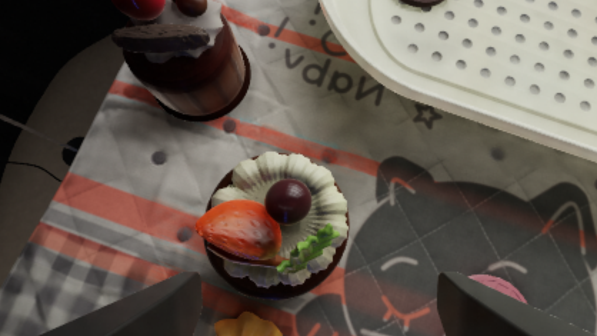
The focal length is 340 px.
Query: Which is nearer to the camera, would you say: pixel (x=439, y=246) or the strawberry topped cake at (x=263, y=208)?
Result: the strawberry topped cake at (x=263, y=208)
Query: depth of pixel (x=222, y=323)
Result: 0.180 m
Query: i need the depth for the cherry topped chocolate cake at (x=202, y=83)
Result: 0.170 m
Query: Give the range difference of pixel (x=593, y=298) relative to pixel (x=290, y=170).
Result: 0.037 m
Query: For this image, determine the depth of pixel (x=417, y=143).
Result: 0.198 m
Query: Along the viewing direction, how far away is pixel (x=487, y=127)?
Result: 0.198 m
